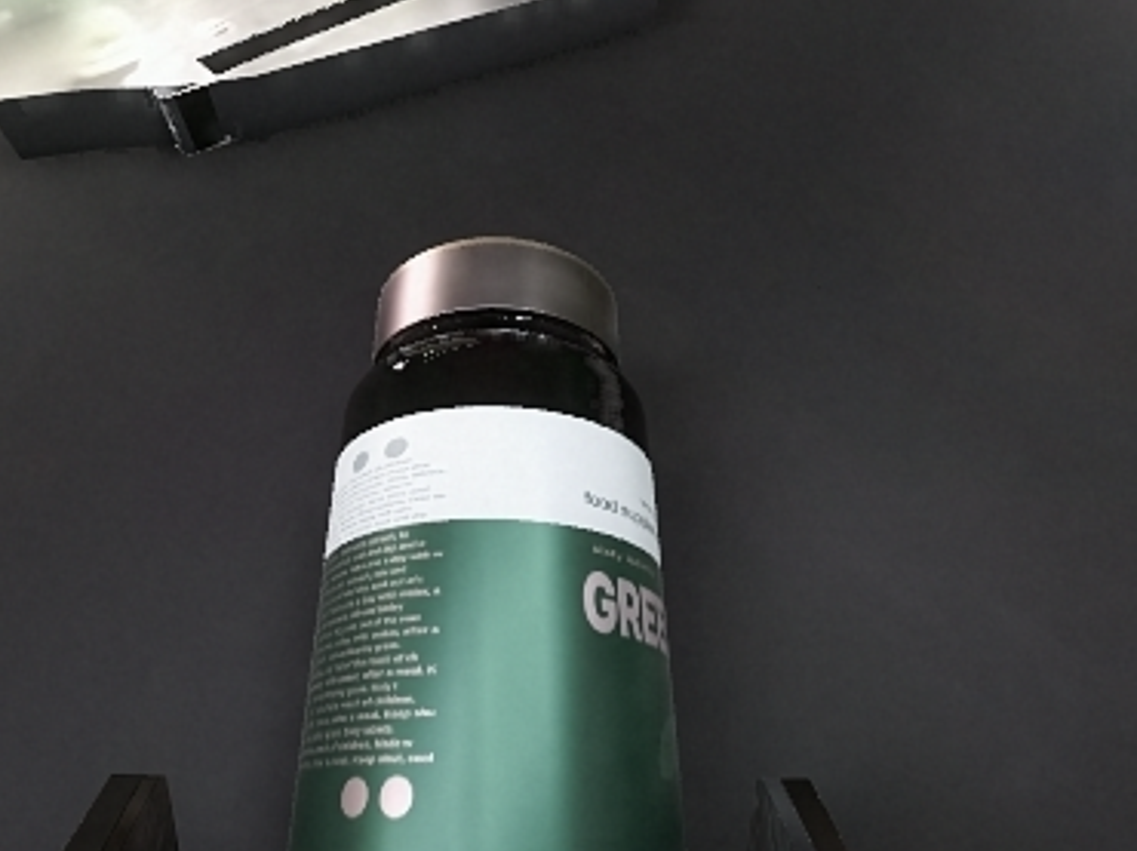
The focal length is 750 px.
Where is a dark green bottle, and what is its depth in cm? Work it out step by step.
Position in the image: (530, 517)
Edge pixels: (317, 622), (666, 622)
Span in pixels = 666 - 317 = 349 px
Physical span ≈ 5.8 cm
Distance = focal length * physical span / span in pixels = 750 * 5.8 / 349 = 12.5 cm
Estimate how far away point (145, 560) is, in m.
0.180
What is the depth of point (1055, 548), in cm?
18.2
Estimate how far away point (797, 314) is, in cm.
21.5
